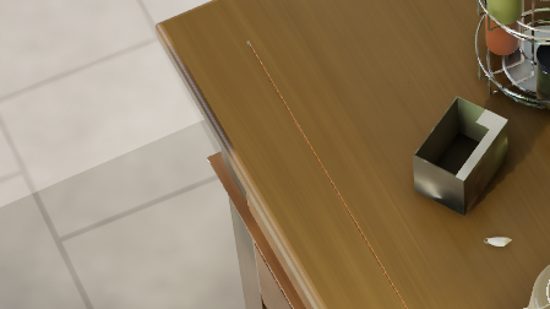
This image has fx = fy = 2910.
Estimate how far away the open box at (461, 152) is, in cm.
348.1
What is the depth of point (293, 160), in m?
3.523
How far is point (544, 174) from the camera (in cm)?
349.8
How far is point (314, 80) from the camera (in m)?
3.584
